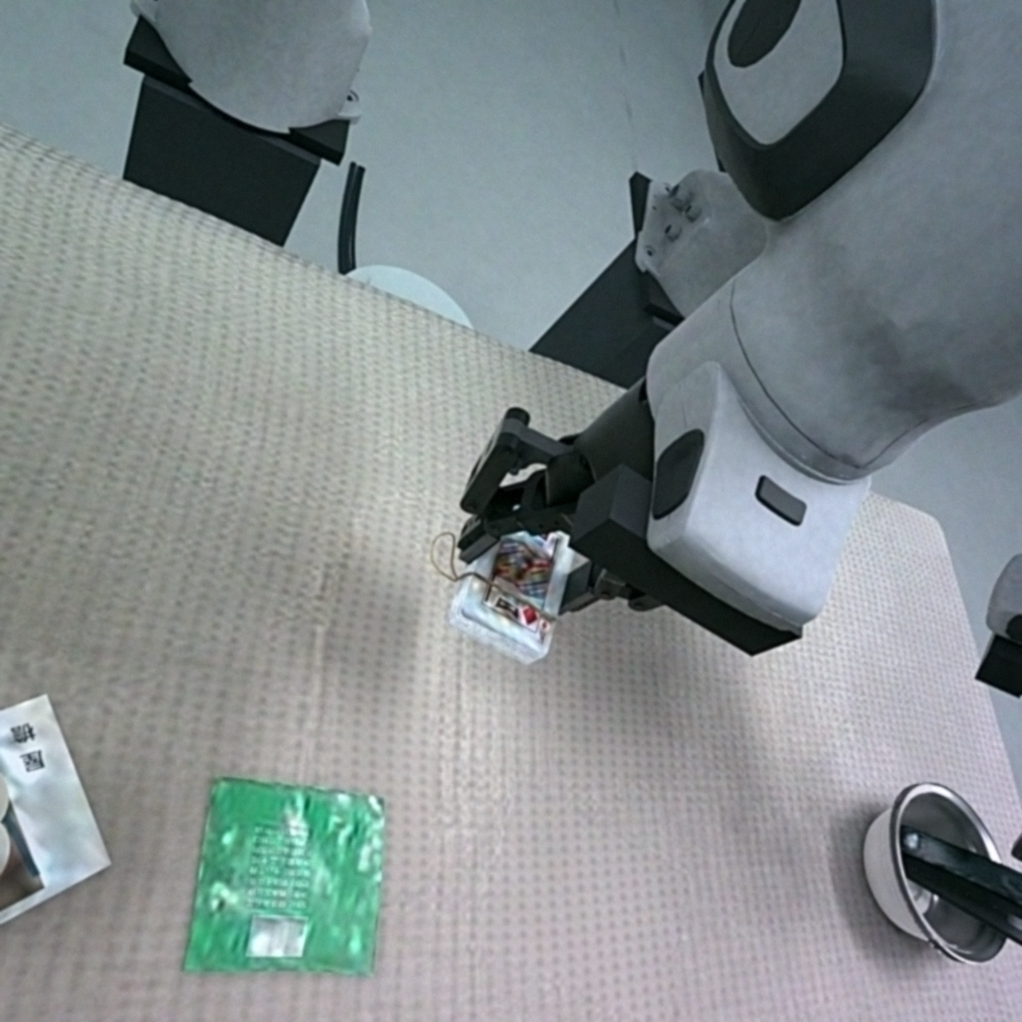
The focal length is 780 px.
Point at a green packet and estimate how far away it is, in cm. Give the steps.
Position in the image: (323, 905)
Edges: (199, 873), (380, 891)
Span in pixels = sqrt((380 - 199)^2 + (891 - 873)^2) = 182 px
Real span: about 9.7 cm
Distance = focal length * real span / span in pixels = 780 * 9.7 / 182 = 41.6 cm
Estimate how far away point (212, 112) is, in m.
0.62
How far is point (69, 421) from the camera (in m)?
0.46
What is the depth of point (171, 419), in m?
0.49
